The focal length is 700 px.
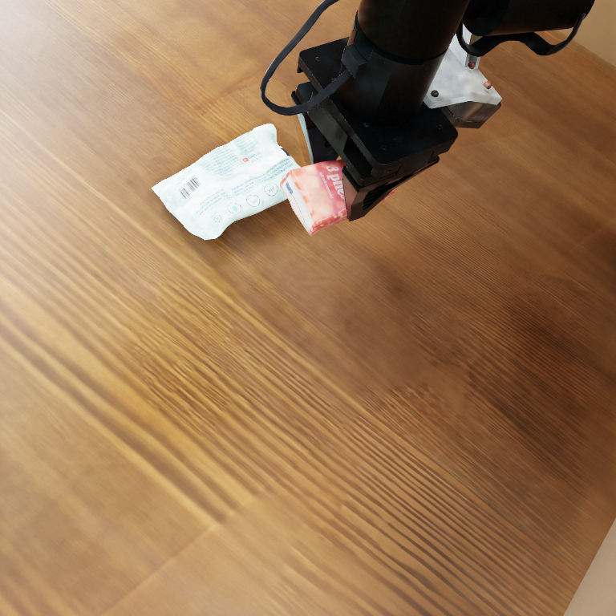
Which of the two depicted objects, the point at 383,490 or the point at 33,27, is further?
the point at 33,27

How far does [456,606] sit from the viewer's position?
49.7cm

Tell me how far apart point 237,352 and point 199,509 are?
125 mm

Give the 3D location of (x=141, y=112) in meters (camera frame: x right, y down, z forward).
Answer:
(-0.155, -0.181, 0.651)

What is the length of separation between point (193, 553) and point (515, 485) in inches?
9.84

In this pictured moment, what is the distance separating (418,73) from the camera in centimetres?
40.3

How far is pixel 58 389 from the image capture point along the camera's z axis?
0.521 meters

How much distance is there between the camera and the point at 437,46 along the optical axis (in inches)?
15.26

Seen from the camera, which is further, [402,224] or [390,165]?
[402,224]

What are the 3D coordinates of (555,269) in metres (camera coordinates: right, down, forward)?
(0.229, -0.036, 0.647)

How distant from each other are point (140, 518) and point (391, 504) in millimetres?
182

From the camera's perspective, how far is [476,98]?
1.528 ft

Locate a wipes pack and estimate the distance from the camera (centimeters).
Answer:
(228, 168), 60.8 centimeters

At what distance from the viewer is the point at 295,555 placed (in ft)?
1.624

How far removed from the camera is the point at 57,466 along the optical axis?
49.6cm

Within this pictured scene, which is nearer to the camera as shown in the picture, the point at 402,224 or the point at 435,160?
the point at 435,160

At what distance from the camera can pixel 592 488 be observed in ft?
1.820

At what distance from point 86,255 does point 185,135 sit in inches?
6.02
